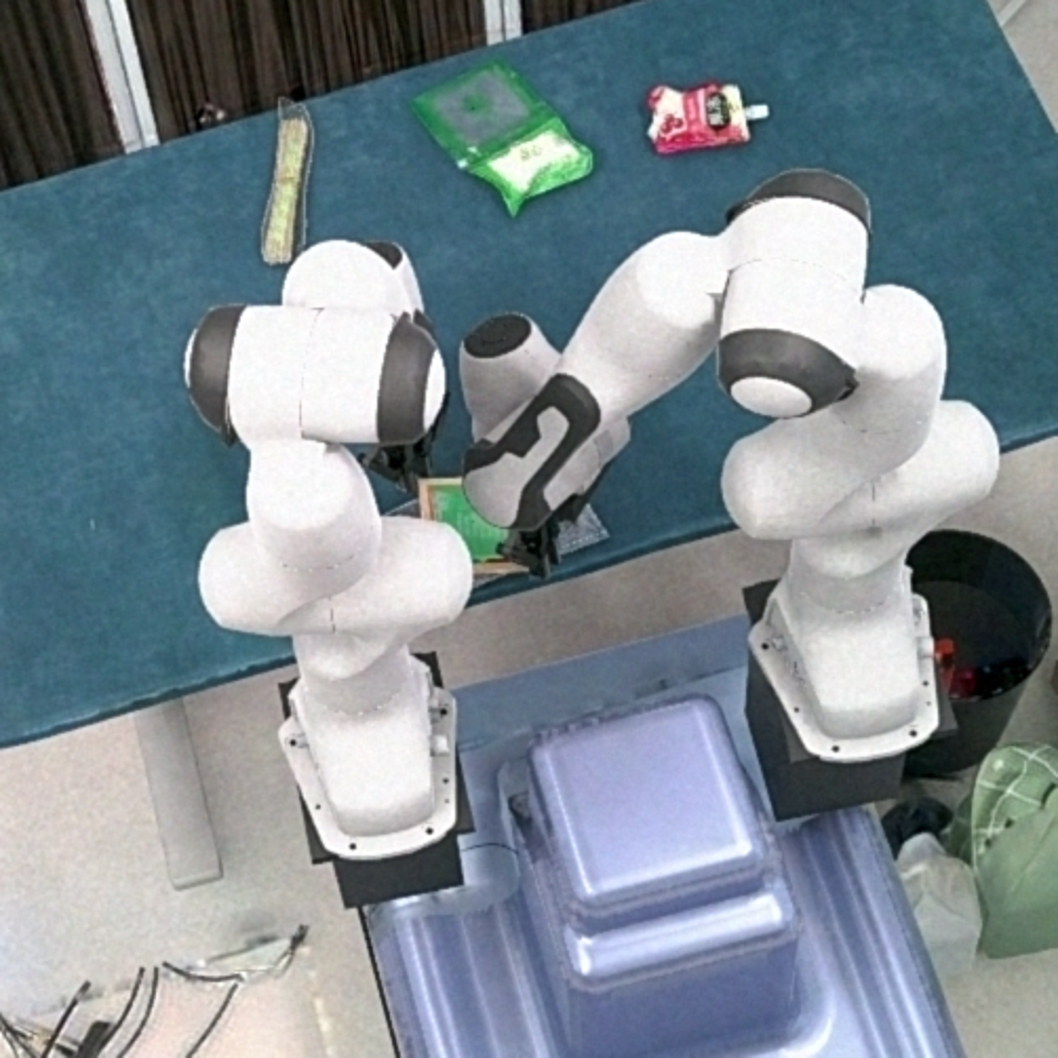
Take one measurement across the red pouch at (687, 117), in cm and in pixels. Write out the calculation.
True span ≈ 11.1 cm
Endpoints: (653, 120), (750, 112)
Span in pixels = √((750 − 653)² + (120 − 112)²) = 97 px
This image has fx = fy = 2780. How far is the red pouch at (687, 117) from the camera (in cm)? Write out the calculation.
Depth = focal length × true span ÷ span in pixels = 2780 × 11.1 ÷ 97 = 318.1 cm
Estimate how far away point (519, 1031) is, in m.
3.097
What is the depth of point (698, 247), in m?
2.363
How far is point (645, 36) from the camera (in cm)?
331.2
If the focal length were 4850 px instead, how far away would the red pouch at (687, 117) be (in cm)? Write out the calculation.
Depth = focal length × true span ÷ span in pixels = 4850 × 11.1 ÷ 97 = 555.0 cm
